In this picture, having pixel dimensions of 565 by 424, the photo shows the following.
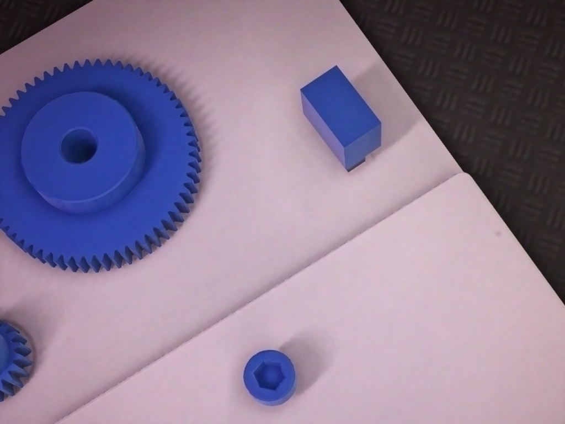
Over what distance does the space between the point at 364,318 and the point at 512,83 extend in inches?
3.52

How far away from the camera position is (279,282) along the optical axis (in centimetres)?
32.5

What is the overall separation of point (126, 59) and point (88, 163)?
0.150 feet

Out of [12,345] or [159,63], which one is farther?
[159,63]

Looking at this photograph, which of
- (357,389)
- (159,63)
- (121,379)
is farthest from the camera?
(159,63)

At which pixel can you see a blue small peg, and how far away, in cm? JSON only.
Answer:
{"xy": [264, 374], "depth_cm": 29.3}

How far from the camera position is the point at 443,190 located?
1.033ft

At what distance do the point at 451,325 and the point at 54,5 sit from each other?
163 millimetres

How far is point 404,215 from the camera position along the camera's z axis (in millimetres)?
314

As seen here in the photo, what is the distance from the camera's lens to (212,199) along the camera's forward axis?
13.17 inches

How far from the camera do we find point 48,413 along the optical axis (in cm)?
32.0

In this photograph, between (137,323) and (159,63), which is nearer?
(137,323)

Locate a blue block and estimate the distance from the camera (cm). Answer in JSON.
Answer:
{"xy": [329, 93], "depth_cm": 31.3}

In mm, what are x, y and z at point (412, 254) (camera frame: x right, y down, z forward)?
(35, 11, 310)

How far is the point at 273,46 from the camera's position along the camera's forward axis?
0.348 metres

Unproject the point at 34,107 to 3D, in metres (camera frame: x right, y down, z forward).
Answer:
(-0.072, -0.030, 0.338)

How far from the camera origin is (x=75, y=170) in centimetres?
32.0

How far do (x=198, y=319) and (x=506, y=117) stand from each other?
0.353 feet

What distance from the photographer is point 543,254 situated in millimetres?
328
